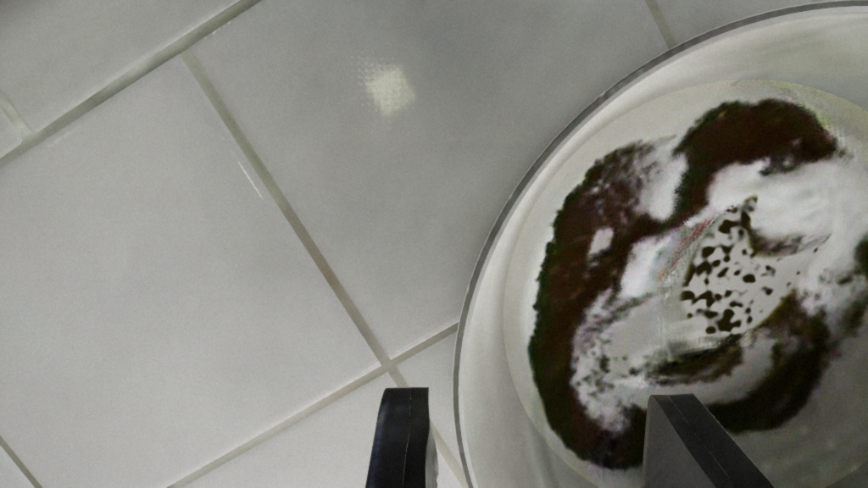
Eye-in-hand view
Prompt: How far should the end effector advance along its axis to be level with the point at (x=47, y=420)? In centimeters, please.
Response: about 9.7 cm

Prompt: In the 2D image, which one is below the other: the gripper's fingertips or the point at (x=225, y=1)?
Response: the gripper's fingertips

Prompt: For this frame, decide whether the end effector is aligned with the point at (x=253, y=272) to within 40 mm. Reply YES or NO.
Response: NO

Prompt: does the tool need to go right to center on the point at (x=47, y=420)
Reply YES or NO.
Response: NO

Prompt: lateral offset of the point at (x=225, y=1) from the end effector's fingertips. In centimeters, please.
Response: left: 6.9 cm

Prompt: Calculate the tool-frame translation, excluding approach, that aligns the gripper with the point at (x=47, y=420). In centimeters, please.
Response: left: 13.0 cm, down: 4.2 cm

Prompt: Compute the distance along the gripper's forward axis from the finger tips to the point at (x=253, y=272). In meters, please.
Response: about 0.096 m

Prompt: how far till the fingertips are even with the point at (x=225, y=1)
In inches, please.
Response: about 3.7 in

